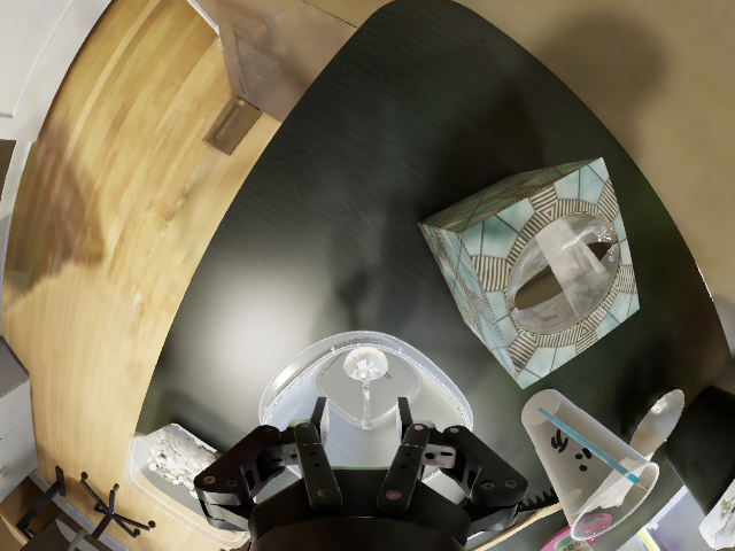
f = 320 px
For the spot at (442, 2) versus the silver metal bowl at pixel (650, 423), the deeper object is the silver metal bowl at pixel (650, 423).
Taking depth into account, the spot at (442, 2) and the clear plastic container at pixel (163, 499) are 694mm apart.
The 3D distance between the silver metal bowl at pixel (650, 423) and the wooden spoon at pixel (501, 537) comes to 313mm.
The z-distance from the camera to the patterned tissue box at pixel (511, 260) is 162mm.
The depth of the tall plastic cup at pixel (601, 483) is 164mm.
